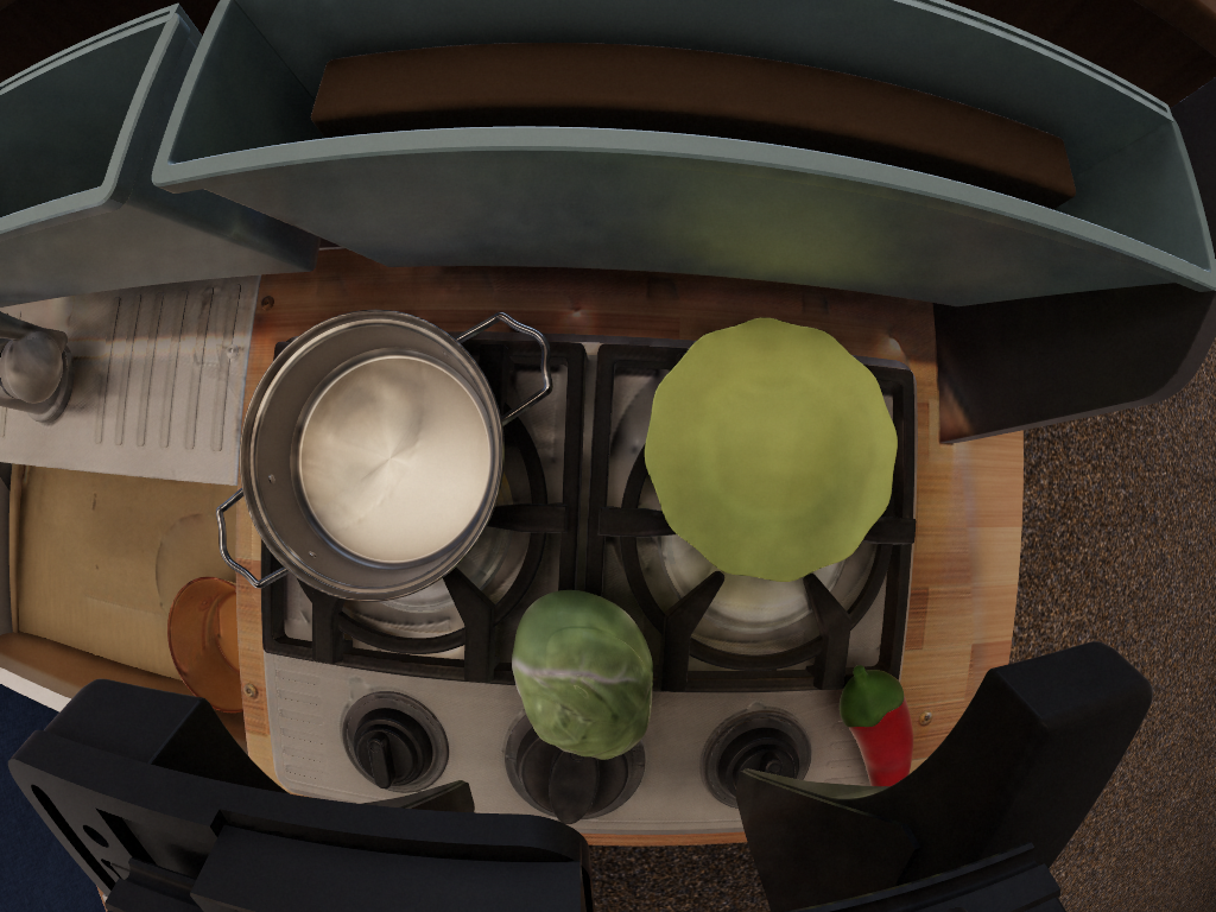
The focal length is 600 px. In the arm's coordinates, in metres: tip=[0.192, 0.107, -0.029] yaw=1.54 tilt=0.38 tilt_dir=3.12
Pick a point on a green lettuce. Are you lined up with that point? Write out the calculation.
Green lettuce: pixel (586, 670)
Going straight down, the gripper lands at: (602, 739)
Gap right in the image: about -0.005 m
Gap up in the image: about 0.025 m
Image right, in the arm's axes = (cos(yaw), sin(yaw)) = (cos(1.54), sin(1.54)) = (0.031, 1.000)
Image up, in the arm's axes = (-sin(yaw), cos(yaw)) = (-1.000, 0.031)
Move = gap right * image right + gap up * image up = -0.005 * (0.031, 1.000) + 0.025 * (-1.000, 0.031) = (-0.025, -0.004) m
Goal = tip + move = (0.192, 0.107) + (-0.025, -0.004) = (0.167, 0.103) m
Distance to move = sqrt((-0.025)^2 + (-0.004)^2) = 0.025 m
Lined up (within 0.02 m)? 0.025 >= 0.02, so no
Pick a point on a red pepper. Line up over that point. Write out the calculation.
Red pepper: pixel (867, 713)
Going straight down, the gripper lands at: (602, 739)
Gap right in the image: about 0.101 m
Gap up in the image: about -0.008 m, ignoring height (the point only appears above the landing spot because of the viewpoint)
Image right, in the arm's axes = (cos(yaw), sin(yaw)) = (cos(1.54), sin(1.54)) = (0.031, 1.000)
Image up, in the arm's axes = (-sin(yaw), cos(yaw)) = (-1.000, 0.031)
Move = gap right * image right + gap up * image up = 0.101 * (0.031, 1.000) + (-0.008) * (-1.000, 0.031) = (0.011, 0.101) m
Goal = tip + move = (0.192, 0.107) + (0.011, 0.101) = (0.203, 0.208) m
Distance to move = sqrt(0.011^2 + 0.101^2) = 0.102 m
Lined up before moving (within 0.02 m)? 0.102 >= 0.02, so no
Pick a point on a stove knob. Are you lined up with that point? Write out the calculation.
Stove knob: pixel (399, 753)
Going straight down, the gripper lands at: (602, 739)
Gap right in the image: about -0.083 m
Gap up in the image: about -0.025 m
Image right, in the arm's axes = (cos(yaw), sin(yaw)) = (cos(1.54), sin(1.54)) = (0.031, 1.000)
Image up, in the arm's axes = (-sin(yaw), cos(yaw)) = (-1.000, 0.031)
Move = gap right * image right + gap up * image up = -0.083 * (0.031, 1.000) + (-0.025) * (-1.000, 0.031) = (0.022, -0.084) m
Goal = tip + move = (0.192, 0.107) + (0.022, -0.084) = (0.214, 0.023) m
Distance to move = sqrt(0.022^2 + (-0.084)^2) = 0.087 m
Lined up (within 0.02 m)? 0.087 >= 0.02, so no
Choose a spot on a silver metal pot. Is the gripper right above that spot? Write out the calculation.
Silver metal pot: pixel (394, 467)
Going straight down, the gripper lands at: (602, 739)
Gap right in the image: about -0.075 m
Gap up in the image: about 0.093 m
Image right, in the arm's axes = (cos(yaw), sin(yaw)) = (cos(1.54), sin(1.54)) = (0.031, 1.000)
Image up, in the arm's axes = (-sin(yaw), cos(yaw)) = (-1.000, 0.031)
Move = gap right * image right + gap up * image up = -0.075 * (0.031, 1.000) + 0.093 * (-1.000, 0.031) = (-0.095, -0.072) m
Goal = tip + move = (0.192, 0.107) + (-0.095, -0.072) = (0.097, 0.035) m
Distance to move = sqrt((-0.095)^2 + (-0.072)^2) = 0.119 m
Lined up (within 0.02 m)? 0.119 >= 0.02, so no
